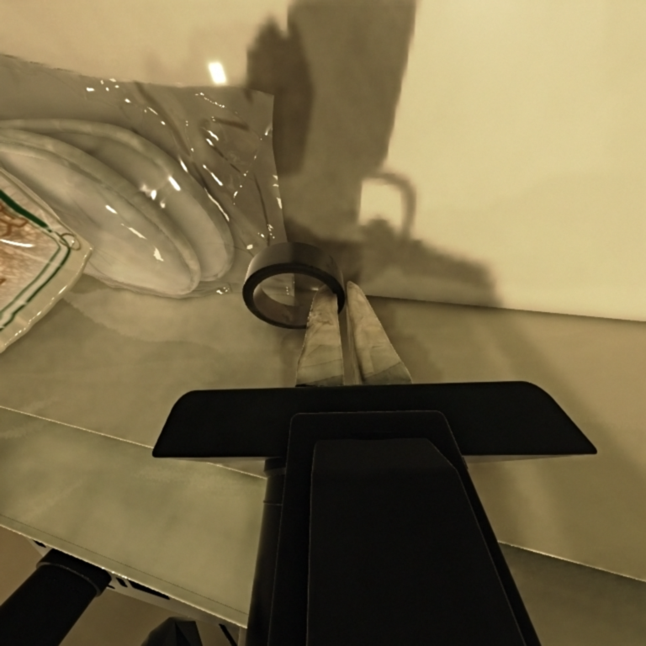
What distance is there between point [388, 55] and the black ring near [327, 265]?
about 3.1 inches
Under 9 inches from the camera, the black ring near [327, 265]?
yes
Which is farther from the spot the photo was taken from, point [616, 595] or point [567, 337]?
point [567, 337]
Let me check the distance from point [2, 211] to point [567, 337].
about 14.0 inches
